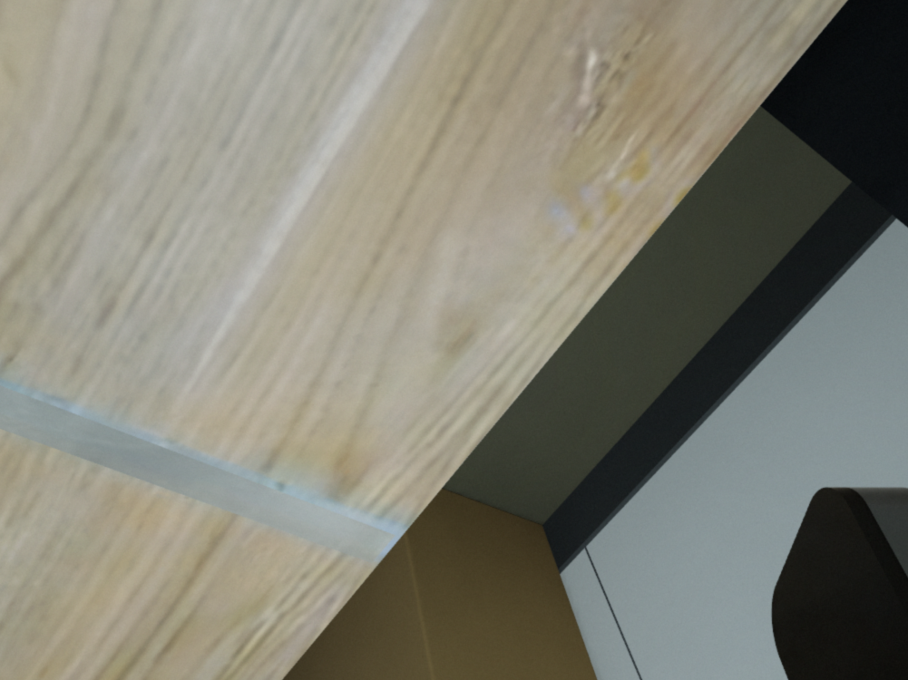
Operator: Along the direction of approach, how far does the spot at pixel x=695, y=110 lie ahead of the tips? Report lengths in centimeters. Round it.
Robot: 21 centimeters
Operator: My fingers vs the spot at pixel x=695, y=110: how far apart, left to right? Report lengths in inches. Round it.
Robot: right by 4 inches
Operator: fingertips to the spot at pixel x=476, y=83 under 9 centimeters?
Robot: no
